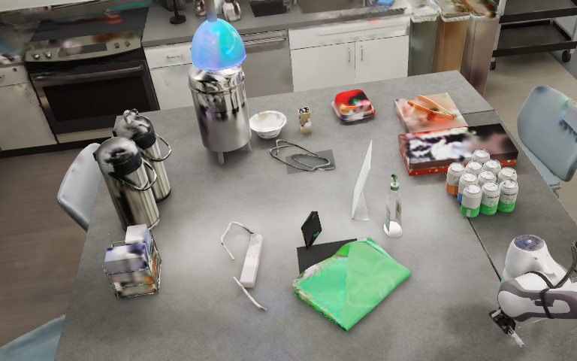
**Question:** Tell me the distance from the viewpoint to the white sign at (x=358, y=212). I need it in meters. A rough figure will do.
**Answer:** About 2.2 m.

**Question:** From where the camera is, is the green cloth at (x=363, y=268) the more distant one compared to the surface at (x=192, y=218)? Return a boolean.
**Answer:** False

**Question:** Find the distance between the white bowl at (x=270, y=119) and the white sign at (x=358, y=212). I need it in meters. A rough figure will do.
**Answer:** About 0.7 m.

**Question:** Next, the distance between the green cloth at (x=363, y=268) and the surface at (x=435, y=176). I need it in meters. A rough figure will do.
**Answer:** About 0.6 m.

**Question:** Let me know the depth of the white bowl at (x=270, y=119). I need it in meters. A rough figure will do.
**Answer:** About 2.7 m.

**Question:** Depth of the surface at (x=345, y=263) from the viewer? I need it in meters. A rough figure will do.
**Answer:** About 2.0 m.

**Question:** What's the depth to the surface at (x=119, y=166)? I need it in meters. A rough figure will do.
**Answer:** About 2.0 m.

